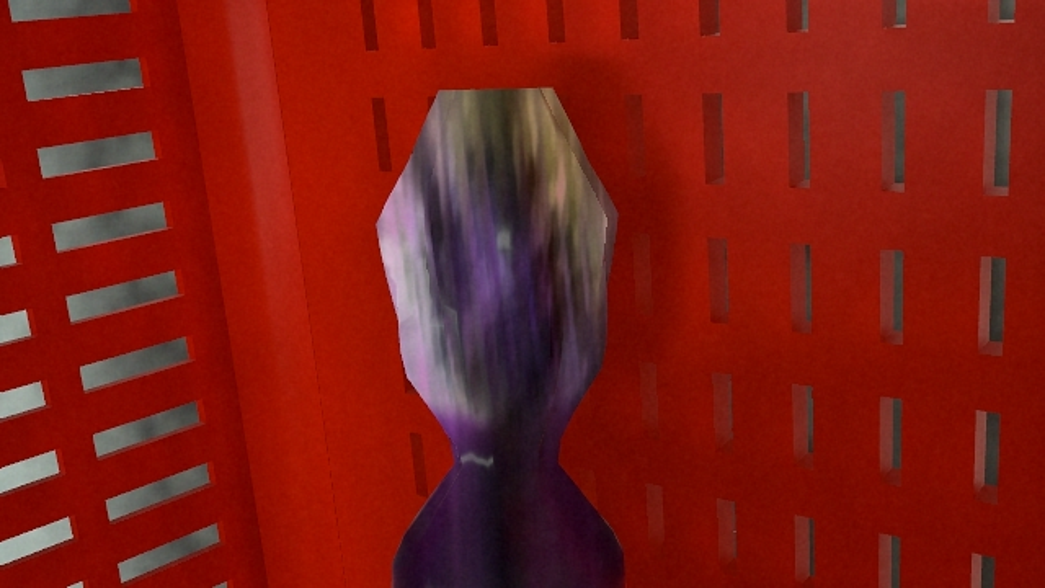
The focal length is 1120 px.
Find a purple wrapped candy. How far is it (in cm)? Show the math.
Location: (498, 237)
Edges: (400, 341), (605, 337)
Span in pixels = √((605 - 400)² + (341 - 337)²) = 205 px
True span ≈ 1.6 cm
Distance = focal length × true span / span in pixels = 1120 × 1.6 / 205 = 8.7 cm
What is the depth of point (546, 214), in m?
0.083
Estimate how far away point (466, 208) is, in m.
0.083
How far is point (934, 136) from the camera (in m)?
0.080
